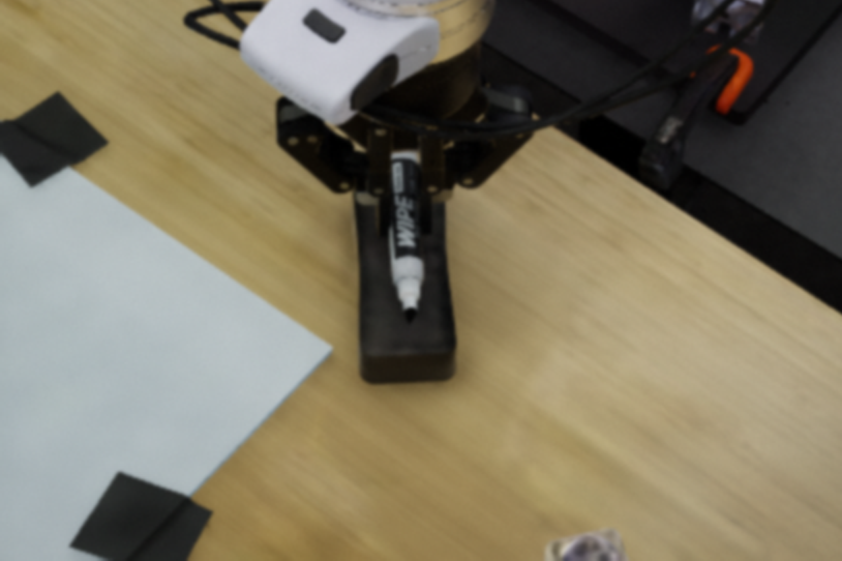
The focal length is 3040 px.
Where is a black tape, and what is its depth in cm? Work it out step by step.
Pixel: (124, 509)
Edge pixels: (93, 508), (195, 545)
Span in the image = sqrt((195 - 93)^2 + (545 - 508)^2) = 109 px
Real span: about 5.6 cm
Depth = focal length * real span / span in the image = 3040 * 5.6 / 109 = 156.2 cm
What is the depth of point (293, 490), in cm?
159.1
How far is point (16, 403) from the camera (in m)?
1.61
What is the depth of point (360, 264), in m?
1.64
